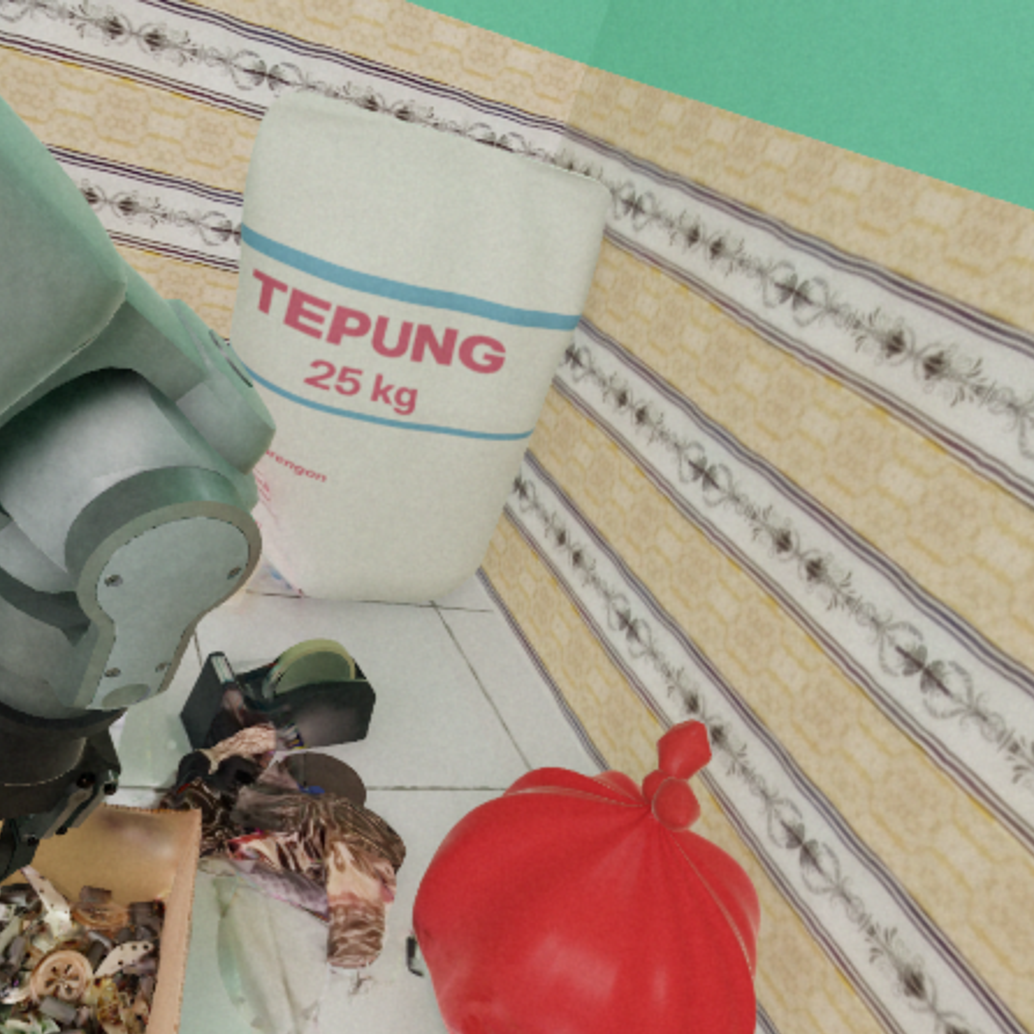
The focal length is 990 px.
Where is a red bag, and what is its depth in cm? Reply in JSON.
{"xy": [525, 921], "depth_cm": 62.8}
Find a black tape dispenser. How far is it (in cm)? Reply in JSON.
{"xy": [209, 715], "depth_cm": 84.4}
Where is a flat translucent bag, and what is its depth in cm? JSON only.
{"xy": [290, 972], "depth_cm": 69.1}
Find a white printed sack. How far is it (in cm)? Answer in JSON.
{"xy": [457, 265], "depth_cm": 100.1}
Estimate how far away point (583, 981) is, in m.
0.606
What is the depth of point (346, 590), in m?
1.120
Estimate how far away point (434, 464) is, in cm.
106.4
